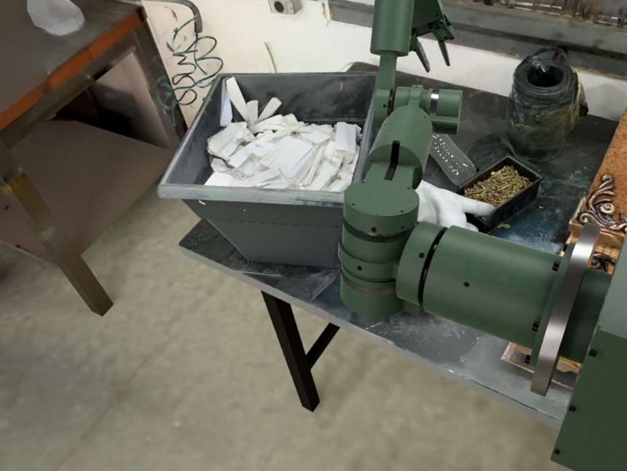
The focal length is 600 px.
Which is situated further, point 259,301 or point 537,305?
point 259,301

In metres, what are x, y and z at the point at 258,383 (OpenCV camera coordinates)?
(-0.206, 0.560, 2.279)

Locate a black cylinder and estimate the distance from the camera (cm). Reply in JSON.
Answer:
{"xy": [553, 114], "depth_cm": 131.5}

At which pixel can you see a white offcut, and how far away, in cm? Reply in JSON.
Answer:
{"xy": [294, 157], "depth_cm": 122.6}

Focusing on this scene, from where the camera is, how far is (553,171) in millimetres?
1389

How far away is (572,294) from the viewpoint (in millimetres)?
555

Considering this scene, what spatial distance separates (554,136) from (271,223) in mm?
688

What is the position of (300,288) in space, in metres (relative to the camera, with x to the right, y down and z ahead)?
(-0.028, 0.112, 1.273)

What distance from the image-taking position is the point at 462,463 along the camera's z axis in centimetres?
196.5

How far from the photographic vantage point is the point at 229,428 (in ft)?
7.139

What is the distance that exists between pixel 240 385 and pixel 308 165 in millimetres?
1303

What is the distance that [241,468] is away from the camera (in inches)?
81.49

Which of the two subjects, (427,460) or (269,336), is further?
(269,336)

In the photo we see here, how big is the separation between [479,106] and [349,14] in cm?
46.9

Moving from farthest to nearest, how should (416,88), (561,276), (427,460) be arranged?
(427,460) → (416,88) → (561,276)

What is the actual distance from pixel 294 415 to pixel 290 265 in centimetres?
103.2

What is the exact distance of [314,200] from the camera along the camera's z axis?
3.419 feet

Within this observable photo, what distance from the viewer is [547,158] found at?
1421mm

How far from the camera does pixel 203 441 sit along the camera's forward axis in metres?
2.158
